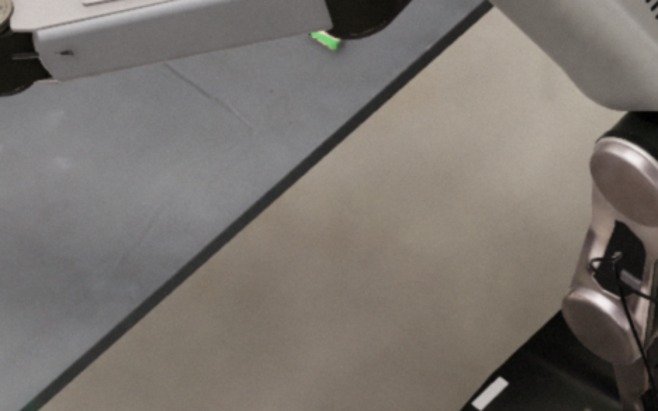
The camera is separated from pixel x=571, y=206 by 4.54 meters.
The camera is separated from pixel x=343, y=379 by 4.40 meters.
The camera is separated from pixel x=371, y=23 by 3.07 meters.
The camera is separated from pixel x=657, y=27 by 3.16 meters.
